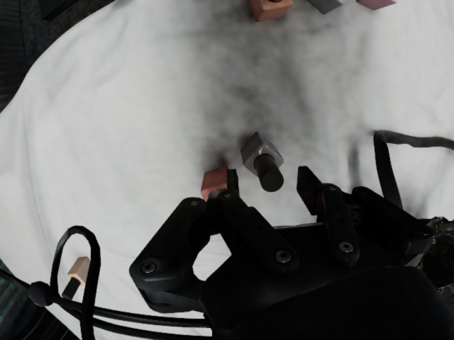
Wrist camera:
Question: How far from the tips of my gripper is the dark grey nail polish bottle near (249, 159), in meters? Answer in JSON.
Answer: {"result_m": 0.026}

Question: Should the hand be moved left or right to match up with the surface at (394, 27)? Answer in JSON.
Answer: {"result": "right"}

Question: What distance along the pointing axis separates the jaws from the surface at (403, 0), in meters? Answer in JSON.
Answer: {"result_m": 0.064}

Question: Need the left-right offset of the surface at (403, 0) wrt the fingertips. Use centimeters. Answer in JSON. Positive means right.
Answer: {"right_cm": 18.3}

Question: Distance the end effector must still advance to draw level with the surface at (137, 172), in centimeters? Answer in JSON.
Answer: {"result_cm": 6.7}

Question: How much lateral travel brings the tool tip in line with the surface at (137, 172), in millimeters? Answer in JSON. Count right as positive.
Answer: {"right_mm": -130}

